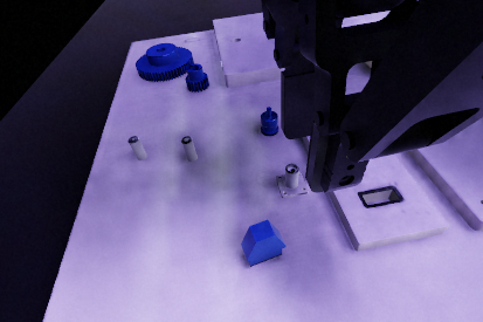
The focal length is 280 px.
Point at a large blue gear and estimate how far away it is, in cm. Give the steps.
Position in the image: (152, 63)
Edges: (136, 70), (191, 53)
Size in pixels = sqrt((191 - 136)^2 + (70 - 53)^2) = 58 px
Actual size ≈ 6.1 cm
Distance = focal length * actual size / size in pixels = 280 * 6.1 / 58 = 29.4 cm
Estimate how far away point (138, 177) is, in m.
0.197
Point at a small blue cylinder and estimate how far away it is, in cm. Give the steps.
Position in the image: (266, 118)
Edges: (269, 106), (269, 135)
Size in pixels = 135 - 106 = 29 px
Actual size ≈ 2.3 cm
Distance = focal length * actual size / size in pixels = 280 * 2.3 / 29 = 22.2 cm
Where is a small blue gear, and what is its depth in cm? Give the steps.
Position in the image: (195, 84)
Edges: (193, 64), (199, 91)
Size in pixels = sqrt((199 - 193)^2 + (91 - 64)^2) = 28 px
Actual size ≈ 2.6 cm
Distance = focal length * actual size / size in pixels = 280 * 2.6 / 28 = 26.0 cm
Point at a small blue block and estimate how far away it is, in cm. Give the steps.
Position in the image: (259, 237)
Edges: (243, 249), (280, 234)
Size in pixels = sqrt((280 - 243)^2 + (249 - 234)^2) = 40 px
Actual size ≈ 2.0 cm
Distance = focal length * actual size / size in pixels = 280 * 2.0 / 40 = 14.0 cm
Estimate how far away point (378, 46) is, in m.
0.074
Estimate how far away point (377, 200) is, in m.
0.169
